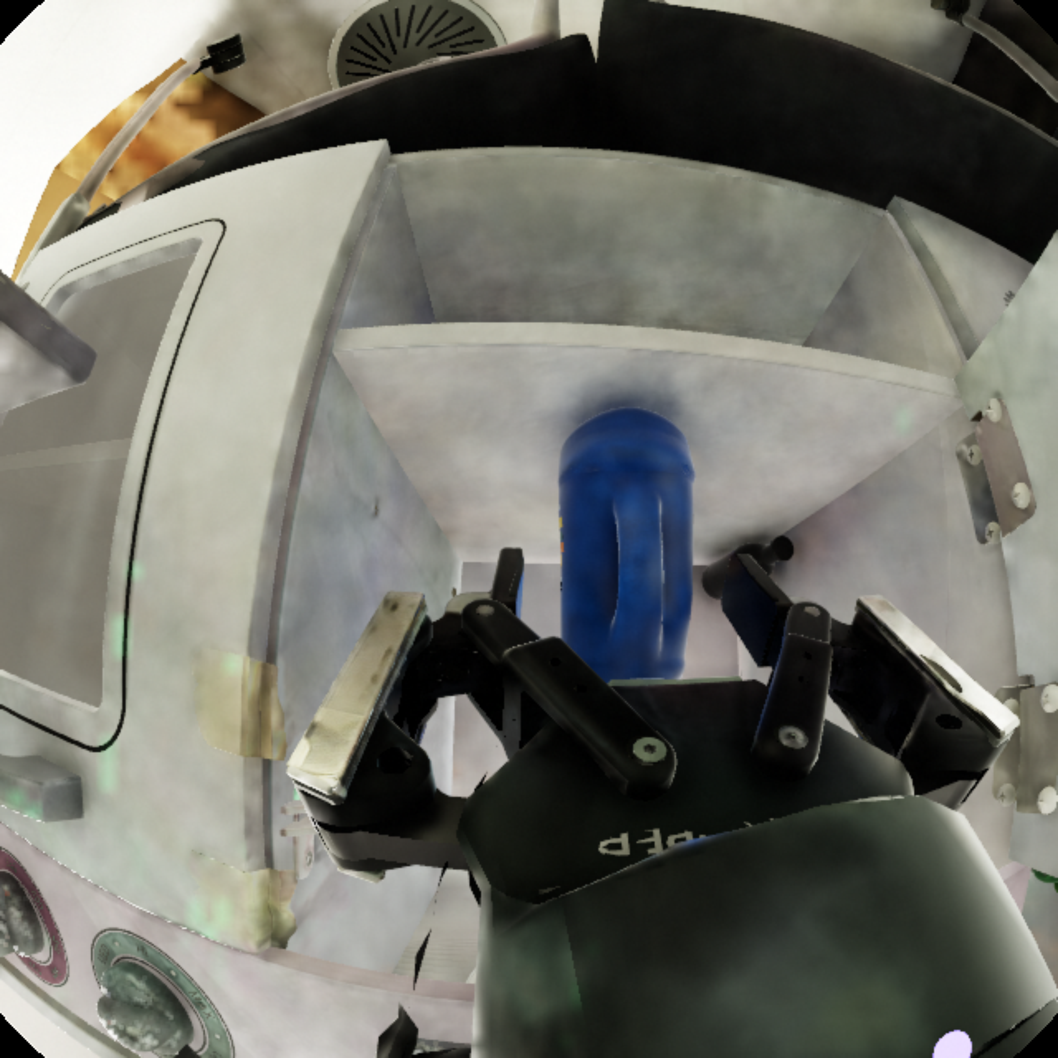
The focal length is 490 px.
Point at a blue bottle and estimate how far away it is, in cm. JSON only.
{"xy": [627, 498], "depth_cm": 14.5}
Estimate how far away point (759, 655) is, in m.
0.13
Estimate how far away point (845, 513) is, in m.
0.24
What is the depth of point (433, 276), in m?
0.24
